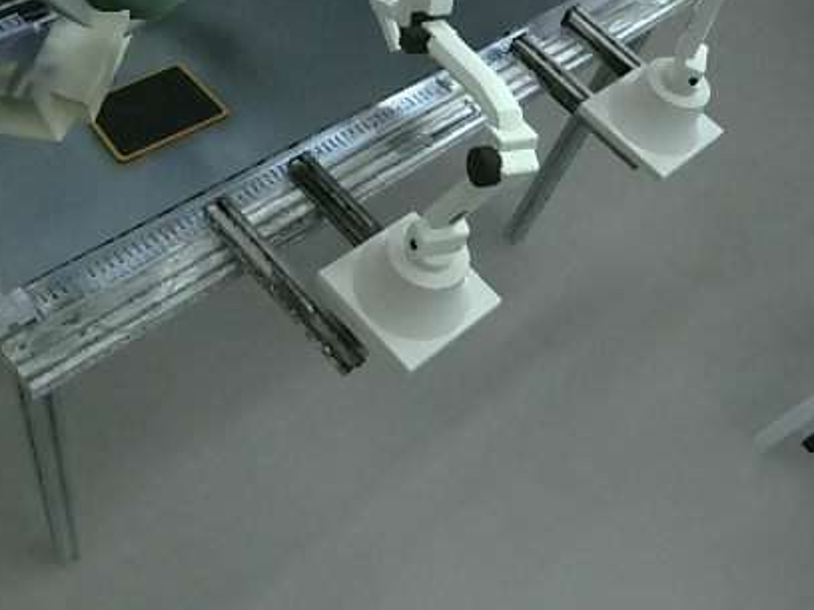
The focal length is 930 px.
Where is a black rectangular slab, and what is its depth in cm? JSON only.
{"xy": [138, 132], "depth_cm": 110.2}
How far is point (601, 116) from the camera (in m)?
1.243
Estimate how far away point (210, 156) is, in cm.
111.8
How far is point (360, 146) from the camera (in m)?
1.182
